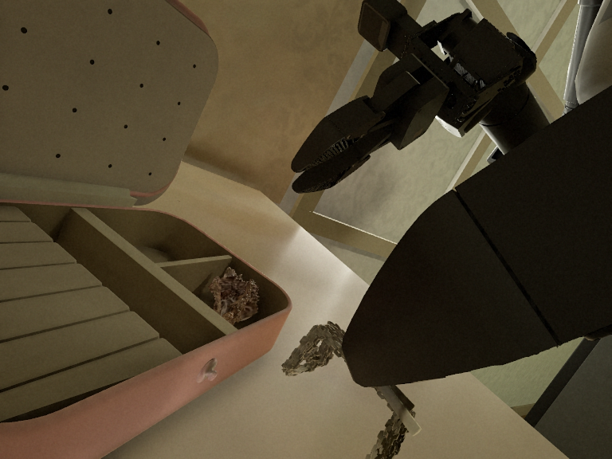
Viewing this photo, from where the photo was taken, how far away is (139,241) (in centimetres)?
23.1

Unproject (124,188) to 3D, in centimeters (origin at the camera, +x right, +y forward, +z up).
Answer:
(-10.4, 21.5, 2.4)

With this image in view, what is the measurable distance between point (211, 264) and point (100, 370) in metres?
0.108

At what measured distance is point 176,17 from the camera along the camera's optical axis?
0.189 metres

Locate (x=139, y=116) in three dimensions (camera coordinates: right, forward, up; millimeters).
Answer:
(-89, 200, 60)

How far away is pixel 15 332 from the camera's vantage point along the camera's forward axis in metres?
0.100

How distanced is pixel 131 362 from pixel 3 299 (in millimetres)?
41

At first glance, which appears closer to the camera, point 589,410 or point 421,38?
point 421,38

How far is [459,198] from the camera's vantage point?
6.1 cm

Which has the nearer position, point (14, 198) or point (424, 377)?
point (424, 377)

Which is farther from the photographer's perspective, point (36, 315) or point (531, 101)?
point (531, 101)

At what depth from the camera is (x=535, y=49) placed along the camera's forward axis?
0.855 m

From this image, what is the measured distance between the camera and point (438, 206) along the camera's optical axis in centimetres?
6.1

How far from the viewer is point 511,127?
0.522 metres

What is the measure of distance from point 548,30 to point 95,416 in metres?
1.081

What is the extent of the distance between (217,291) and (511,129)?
50.3 cm

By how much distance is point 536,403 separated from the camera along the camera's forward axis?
504mm
